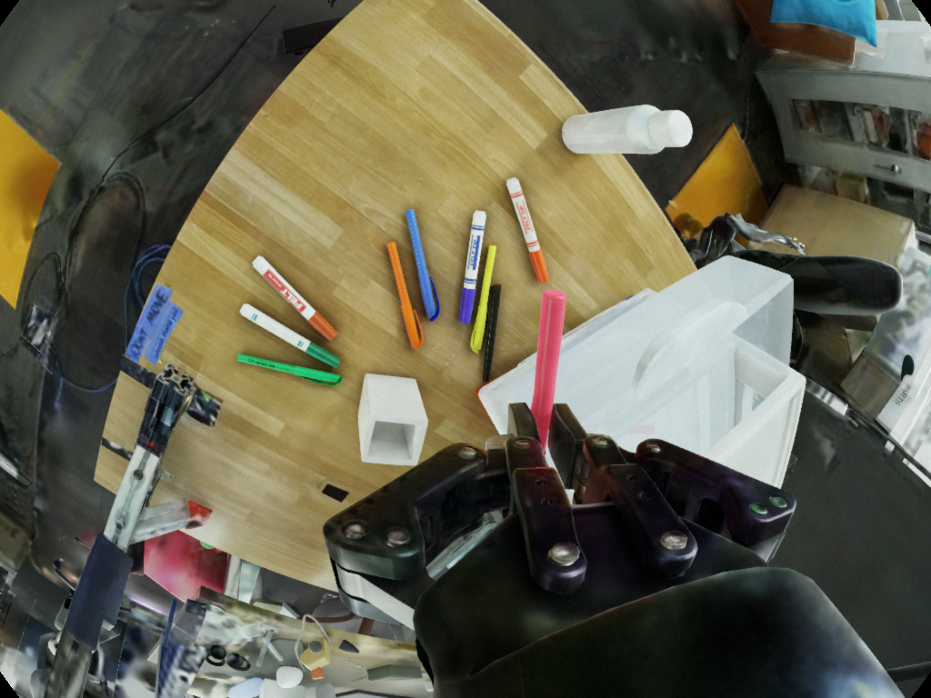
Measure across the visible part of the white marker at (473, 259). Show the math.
Physical span ≈ 9.3 cm
Endpoints: (469, 288), (480, 210)
Apparent span = √((480 − 469)² + (288 − 210)²) = 79 px
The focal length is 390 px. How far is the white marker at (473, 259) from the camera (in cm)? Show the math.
Depth = focal length × physical span / apparent span = 390 × 9.3 / 79 = 45.9 cm
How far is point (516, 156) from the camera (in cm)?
41.9
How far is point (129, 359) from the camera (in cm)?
37.8
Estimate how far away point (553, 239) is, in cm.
47.5
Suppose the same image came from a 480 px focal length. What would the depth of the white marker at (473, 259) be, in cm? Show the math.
Depth = focal length × physical span / apparent span = 480 × 9.3 / 79 = 56.5 cm
